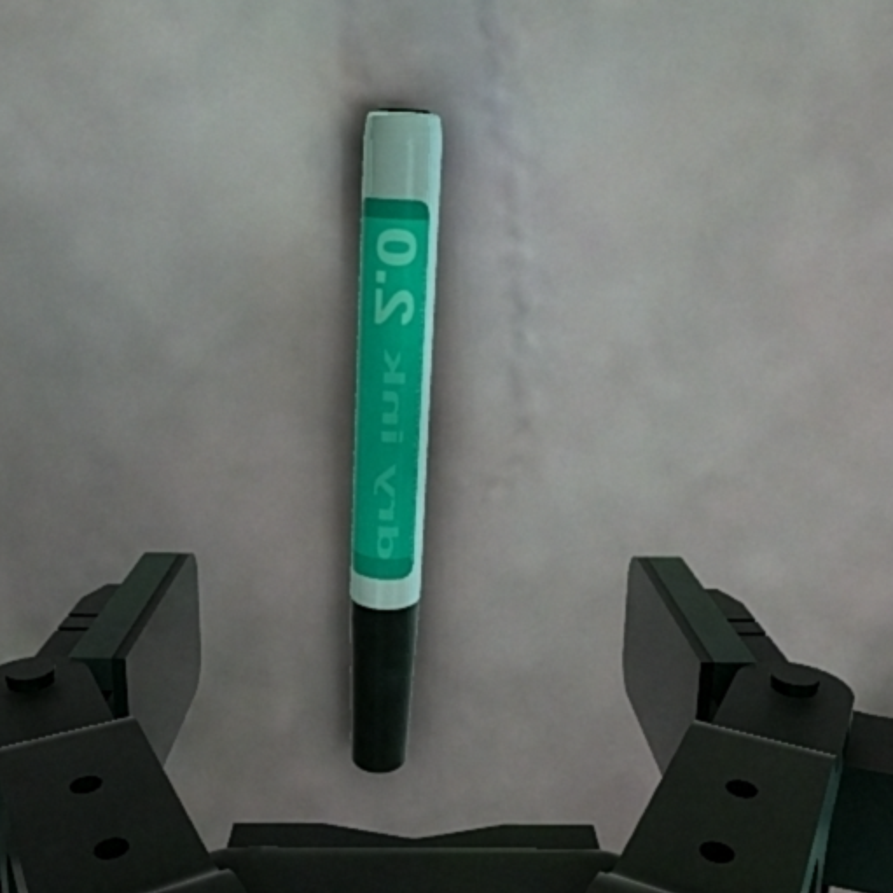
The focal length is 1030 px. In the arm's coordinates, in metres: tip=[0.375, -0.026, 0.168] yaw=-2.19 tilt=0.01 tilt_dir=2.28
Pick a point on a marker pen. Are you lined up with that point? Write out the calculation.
Marker pen: pixel (390, 187)
Where the gripper would land: (413, 469)
Offset right in the image ≈ -0.006 m
Offset up in the image ≈ 0.061 m
Image right, in the arm's axes = (cos(yaw), sin(yaw)) = (cos(-2.19), sin(-2.19)) = (-0.580, -0.814)
Image up, in the arm's axes = (-sin(yaw), cos(yaw)) = (0.814, -0.580)
Move = offset right × image right + offset up × image up = -0.006 × (-0.580, -0.814) + 0.061 × (0.814, -0.580) = (0.053, -0.030) m
Target = tip + move = (0.375, -0.026) + (0.053, -0.030) = (0.428, -0.056) m
Length of the move = √(0.053² + (-0.030)²) = 0.061 m
Lined up (within 0.02 m)? 0.061 ≥ 0.02, so no
